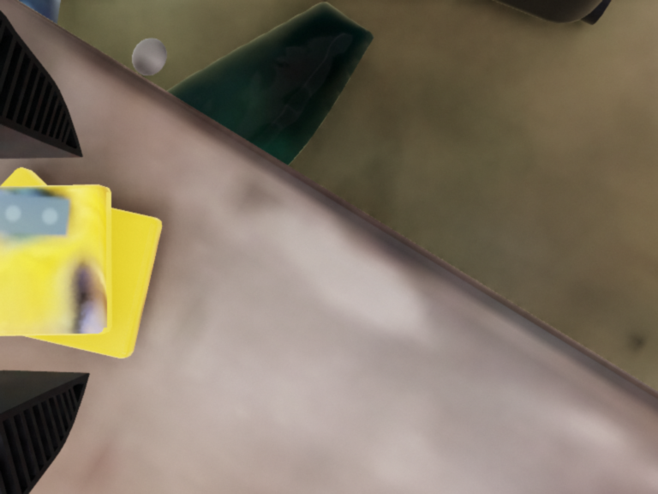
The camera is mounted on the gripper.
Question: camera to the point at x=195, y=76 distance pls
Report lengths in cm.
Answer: 77.8 centimeters

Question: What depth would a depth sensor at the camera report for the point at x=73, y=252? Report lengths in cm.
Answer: 18.3 centimeters

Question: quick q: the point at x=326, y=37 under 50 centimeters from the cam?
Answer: No

